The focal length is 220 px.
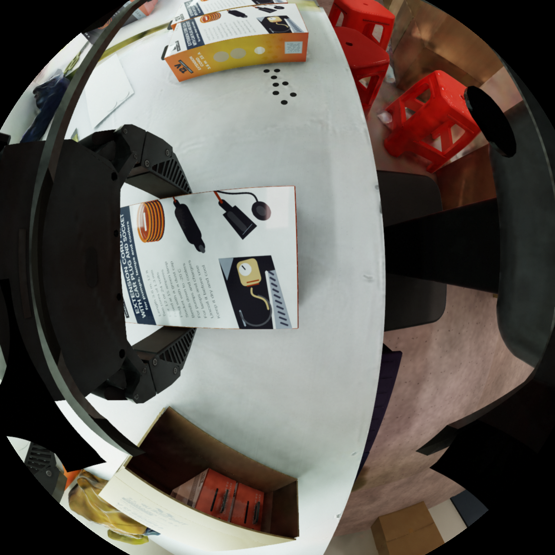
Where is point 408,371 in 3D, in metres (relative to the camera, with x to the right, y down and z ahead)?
(0.759, 0.547, 1.016)

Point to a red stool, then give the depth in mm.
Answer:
(431,116), 555 mm

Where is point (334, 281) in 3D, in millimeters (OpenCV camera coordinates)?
(53, 4, 196)

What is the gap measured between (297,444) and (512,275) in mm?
280

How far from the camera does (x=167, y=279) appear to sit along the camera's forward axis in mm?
149

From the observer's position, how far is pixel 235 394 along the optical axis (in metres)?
0.21

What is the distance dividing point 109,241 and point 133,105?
286 millimetres

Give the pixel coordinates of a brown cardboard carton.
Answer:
(180, 452)

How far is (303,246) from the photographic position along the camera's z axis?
0.19m

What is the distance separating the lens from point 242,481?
22.4 centimetres

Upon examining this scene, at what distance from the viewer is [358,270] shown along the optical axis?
194 mm

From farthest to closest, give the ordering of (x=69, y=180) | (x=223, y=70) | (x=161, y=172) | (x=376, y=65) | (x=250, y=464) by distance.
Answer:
1. (x=376, y=65)
2. (x=250, y=464)
3. (x=223, y=70)
4. (x=161, y=172)
5. (x=69, y=180)

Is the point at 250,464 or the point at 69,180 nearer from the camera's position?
the point at 69,180

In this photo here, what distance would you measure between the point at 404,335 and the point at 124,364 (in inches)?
47.81

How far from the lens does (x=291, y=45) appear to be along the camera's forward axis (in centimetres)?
14.3

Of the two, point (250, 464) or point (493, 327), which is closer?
point (250, 464)

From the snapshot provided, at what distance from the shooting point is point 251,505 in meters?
0.19

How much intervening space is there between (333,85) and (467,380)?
184.1 cm

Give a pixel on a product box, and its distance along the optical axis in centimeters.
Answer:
[165,260], 14.7 centimeters

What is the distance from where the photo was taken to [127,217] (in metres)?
0.15

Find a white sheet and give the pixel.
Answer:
(96, 114)
